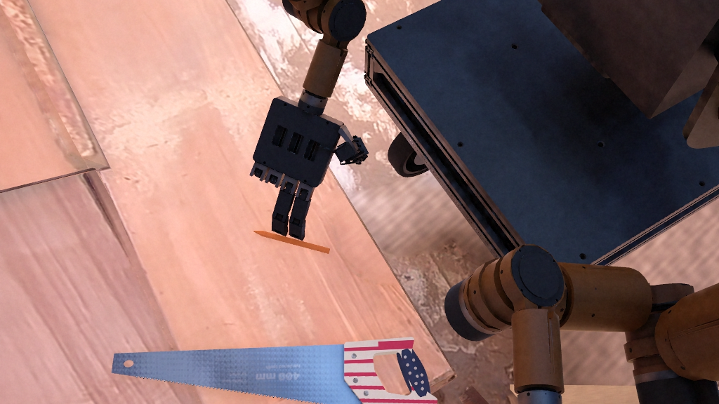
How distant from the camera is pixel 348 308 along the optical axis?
1.271 metres

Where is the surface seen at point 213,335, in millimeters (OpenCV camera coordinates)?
(-258, 237, 1246)

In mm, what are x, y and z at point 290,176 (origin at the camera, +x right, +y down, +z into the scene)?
(-119, -44, 1212)

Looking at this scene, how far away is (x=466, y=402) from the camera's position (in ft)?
4.239

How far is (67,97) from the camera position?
4.683ft

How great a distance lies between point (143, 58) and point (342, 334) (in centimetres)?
75.0

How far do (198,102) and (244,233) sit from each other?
0.323 metres

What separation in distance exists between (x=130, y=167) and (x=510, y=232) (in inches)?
29.97

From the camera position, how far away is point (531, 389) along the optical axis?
2.374 ft

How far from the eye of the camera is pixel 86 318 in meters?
1.265

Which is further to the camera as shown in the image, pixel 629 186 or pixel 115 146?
pixel 115 146

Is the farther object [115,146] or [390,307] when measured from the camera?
[115,146]

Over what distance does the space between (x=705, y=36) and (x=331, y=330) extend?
75.7cm

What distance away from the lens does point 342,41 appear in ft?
3.767

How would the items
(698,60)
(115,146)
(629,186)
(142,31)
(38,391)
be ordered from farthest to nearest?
(142,31)
(115,146)
(38,391)
(629,186)
(698,60)

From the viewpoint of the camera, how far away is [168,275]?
1.296 m

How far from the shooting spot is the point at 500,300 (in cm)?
79.6
